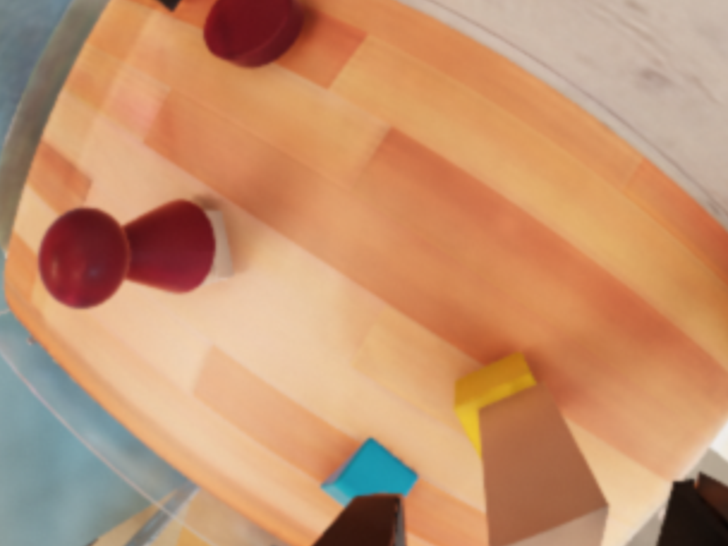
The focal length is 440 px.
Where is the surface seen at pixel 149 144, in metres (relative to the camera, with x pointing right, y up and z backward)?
(-0.106, 0.064, -0.192)

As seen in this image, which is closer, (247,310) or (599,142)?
(599,142)

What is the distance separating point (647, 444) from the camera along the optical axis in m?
0.15

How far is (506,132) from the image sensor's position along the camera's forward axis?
15.7 cm

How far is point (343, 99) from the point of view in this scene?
0.557ft

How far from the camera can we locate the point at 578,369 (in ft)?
0.52

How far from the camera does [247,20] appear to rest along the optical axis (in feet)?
0.52

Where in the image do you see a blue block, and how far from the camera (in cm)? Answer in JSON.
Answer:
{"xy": [367, 477], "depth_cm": 16.9}

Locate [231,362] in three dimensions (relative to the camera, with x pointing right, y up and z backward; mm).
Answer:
(-62, -39, -191)

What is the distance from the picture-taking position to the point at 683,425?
0.15 m

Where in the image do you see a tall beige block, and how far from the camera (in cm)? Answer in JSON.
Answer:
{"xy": [549, 494], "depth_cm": 7.5}

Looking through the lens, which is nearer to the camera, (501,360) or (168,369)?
(501,360)

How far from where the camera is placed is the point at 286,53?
17.4 cm

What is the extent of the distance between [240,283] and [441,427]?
106mm

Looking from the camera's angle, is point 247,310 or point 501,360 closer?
point 501,360

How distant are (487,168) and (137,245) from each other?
12.9cm

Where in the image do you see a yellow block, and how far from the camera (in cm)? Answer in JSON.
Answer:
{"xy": [472, 396], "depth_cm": 14.1}

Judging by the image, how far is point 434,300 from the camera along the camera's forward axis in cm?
16.8

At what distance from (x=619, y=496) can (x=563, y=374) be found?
7.2 centimetres

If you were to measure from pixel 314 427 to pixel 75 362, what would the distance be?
154 millimetres

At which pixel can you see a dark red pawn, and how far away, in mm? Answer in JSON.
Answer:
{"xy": [80, 243], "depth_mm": 109}
